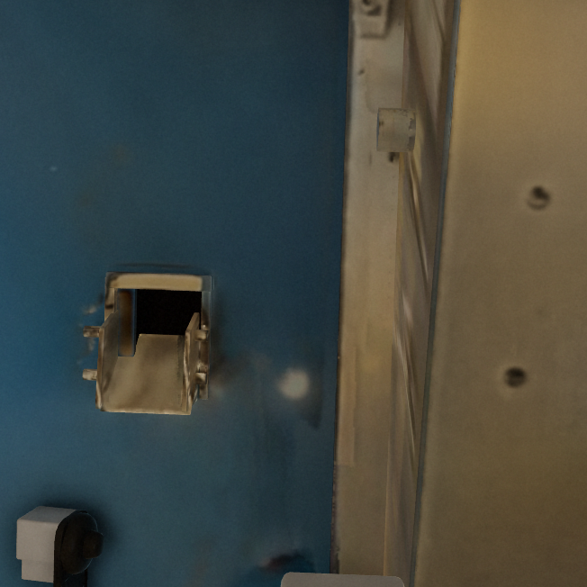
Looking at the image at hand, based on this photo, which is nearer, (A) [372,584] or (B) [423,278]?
(A) [372,584]

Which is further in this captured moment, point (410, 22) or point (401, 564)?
point (410, 22)

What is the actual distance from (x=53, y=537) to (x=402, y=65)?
23.4 centimetres

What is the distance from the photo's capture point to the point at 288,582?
4.27 inches

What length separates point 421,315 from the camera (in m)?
0.202

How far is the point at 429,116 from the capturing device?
19.8 centimetres

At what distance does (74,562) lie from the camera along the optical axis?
0.304m

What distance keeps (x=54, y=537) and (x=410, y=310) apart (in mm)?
179

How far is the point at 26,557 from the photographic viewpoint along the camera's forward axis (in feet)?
1.013

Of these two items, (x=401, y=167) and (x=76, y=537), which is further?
(x=76, y=537)

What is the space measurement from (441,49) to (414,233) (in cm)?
6.2

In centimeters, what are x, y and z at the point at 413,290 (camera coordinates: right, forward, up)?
(3.6, 22.4, 0.1)

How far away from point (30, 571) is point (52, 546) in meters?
0.016

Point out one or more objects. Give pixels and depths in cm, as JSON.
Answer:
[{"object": "black white component", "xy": [76, 537], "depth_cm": 30.4}]

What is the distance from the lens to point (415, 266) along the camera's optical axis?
221mm

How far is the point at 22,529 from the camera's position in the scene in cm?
30.9

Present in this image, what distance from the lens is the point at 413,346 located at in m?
0.219

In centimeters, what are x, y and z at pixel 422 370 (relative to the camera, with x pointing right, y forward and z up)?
(3.4, 19.6, -2.0)
